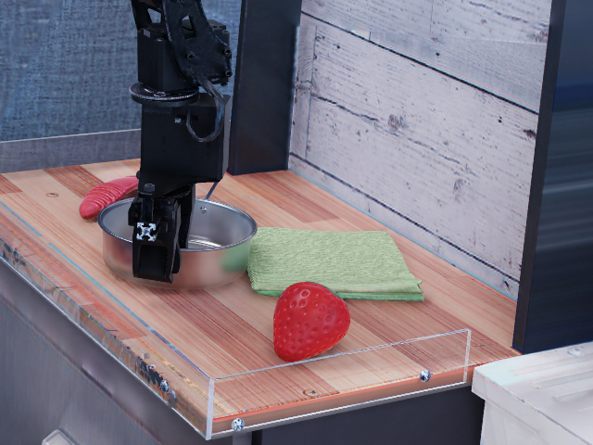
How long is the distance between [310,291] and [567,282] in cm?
14.8

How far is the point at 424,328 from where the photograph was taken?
972 millimetres

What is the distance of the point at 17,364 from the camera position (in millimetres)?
1123

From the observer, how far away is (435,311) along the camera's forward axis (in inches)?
39.30

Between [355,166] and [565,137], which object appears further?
[355,166]

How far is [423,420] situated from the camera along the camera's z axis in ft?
3.042

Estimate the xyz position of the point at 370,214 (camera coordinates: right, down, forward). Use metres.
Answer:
(0.050, -0.005, 1.147)

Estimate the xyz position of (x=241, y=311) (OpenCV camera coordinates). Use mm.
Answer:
(-32, 51, 978)

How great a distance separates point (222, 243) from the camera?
1.069m

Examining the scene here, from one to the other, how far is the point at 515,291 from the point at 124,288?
0.235 metres

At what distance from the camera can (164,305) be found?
978mm

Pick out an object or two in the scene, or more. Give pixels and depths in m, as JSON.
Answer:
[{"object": "red strawberry", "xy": [313, 332], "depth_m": 0.906}]

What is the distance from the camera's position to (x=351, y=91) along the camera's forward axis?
114.9 centimetres

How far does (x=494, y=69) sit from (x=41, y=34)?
1.243ft

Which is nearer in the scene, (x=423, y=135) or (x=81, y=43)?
(x=423, y=135)

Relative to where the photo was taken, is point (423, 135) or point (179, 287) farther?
point (423, 135)

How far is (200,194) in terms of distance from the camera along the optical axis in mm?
1168

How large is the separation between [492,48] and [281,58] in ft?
0.747
